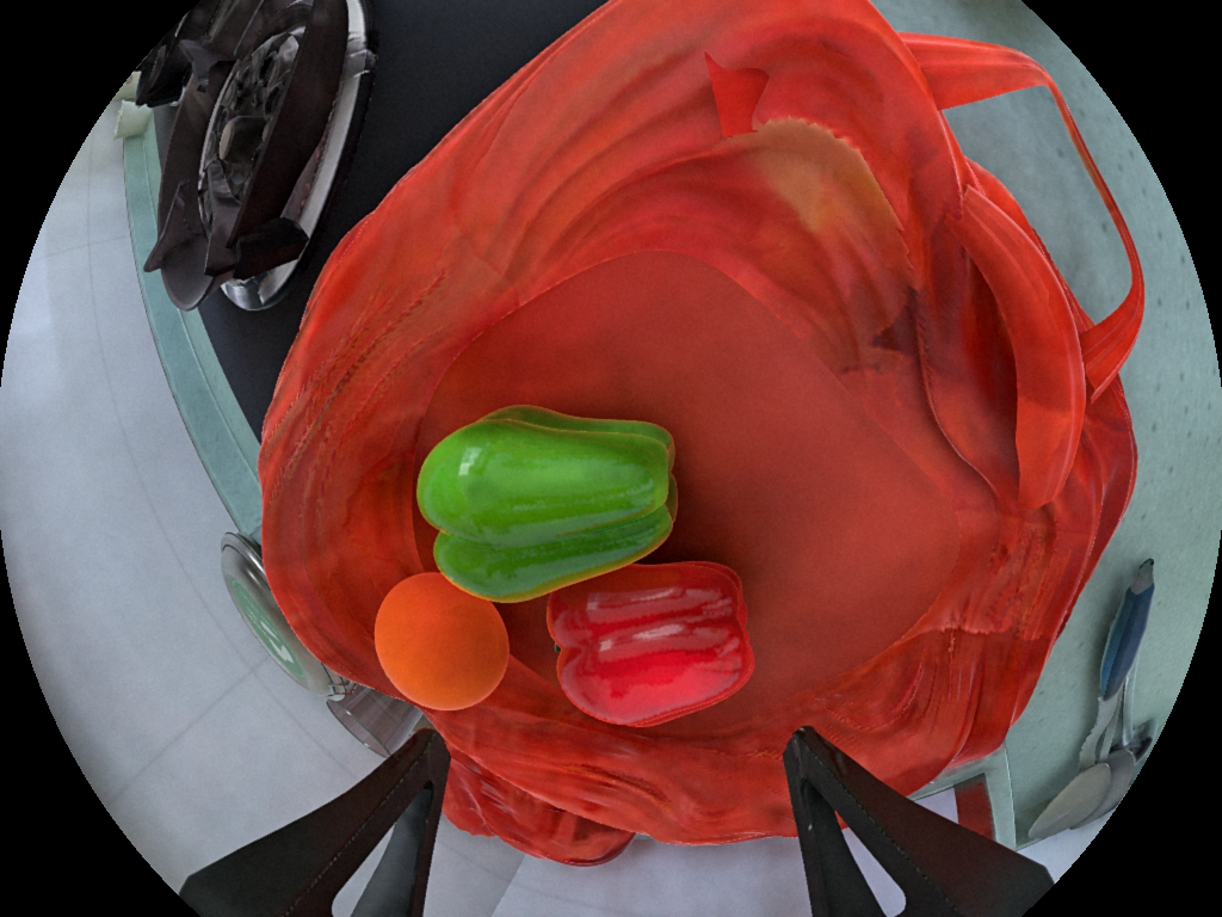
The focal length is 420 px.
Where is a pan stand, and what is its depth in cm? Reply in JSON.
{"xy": [238, 241], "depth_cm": 12.5}
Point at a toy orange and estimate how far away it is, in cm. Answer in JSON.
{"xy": [423, 632], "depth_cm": 17.6}
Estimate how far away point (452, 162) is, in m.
0.10
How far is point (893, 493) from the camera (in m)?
0.14
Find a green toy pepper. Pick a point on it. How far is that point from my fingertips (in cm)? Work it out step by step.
Where the fingertips would meet: at (617, 755), depth ≈ 8.8 cm
Green toy pepper: at (523, 467), depth ≈ 11.1 cm
Forward = object depth - fingertip depth = 11.1 - 8.8 = 2.3 cm
Right of the fingertips ≈ -2.5 cm
Down from the fingertips ≈ -7.2 cm
Distance = sqrt(forward^2 + right^2 + down^2) = sqrt(2.3^2 + (-2.5)^2 + (-7.2)^2) = 8.0 cm
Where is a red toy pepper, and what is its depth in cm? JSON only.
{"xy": [650, 675], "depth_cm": 13.4}
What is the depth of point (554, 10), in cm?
9.4
